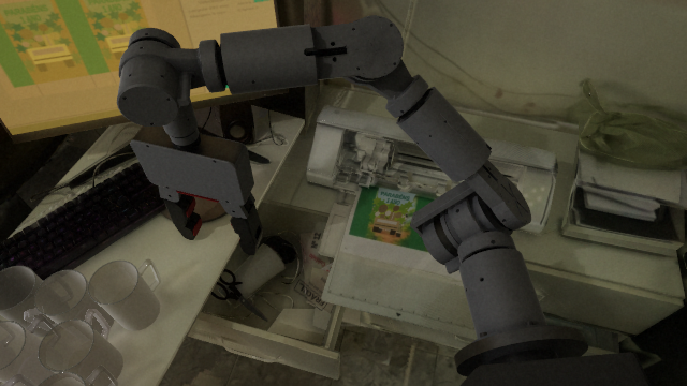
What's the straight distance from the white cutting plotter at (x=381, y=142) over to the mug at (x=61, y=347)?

From the white cutting plotter at (x=381, y=142) to the mug at (x=61, y=347) it is 749mm.

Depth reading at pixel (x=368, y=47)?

In this image, the depth of pixel (x=368, y=47) is roughly 558mm.

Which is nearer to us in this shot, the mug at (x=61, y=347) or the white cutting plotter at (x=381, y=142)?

Looking at the mug at (x=61, y=347) and the white cutting plotter at (x=381, y=142), the camera sits closer to the mug.

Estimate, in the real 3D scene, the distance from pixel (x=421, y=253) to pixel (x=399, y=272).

Pixel (x=421, y=253) and pixel (x=399, y=272) are 68mm apart.

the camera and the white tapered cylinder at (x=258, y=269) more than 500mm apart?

Yes

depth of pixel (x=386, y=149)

The depth of pixel (x=386, y=149) is 1089mm.

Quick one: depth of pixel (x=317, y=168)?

Pixel (x=317, y=168) appears at a camera distance of 1104mm.

